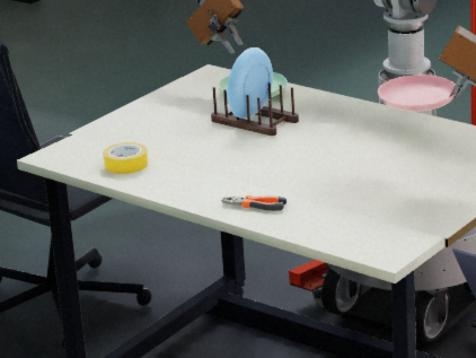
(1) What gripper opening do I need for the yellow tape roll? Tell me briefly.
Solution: Probably around 0.11 metres.
